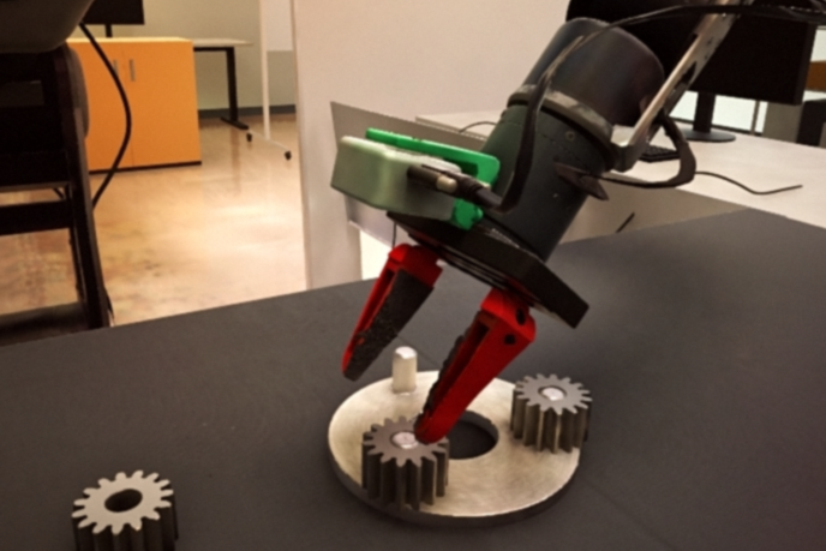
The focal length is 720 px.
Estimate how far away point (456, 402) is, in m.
0.31
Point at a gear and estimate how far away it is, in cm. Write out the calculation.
Pixel: (418, 463)
Opposite edges: (361, 463), (448, 463)
Size in pixels = 448 - 361 = 87 px
Real size: about 4.2 cm
Distance = focal length * real size / size in pixels = 720 * 4.2 / 87 = 34.8 cm
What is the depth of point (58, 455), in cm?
38.6
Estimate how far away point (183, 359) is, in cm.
49.1
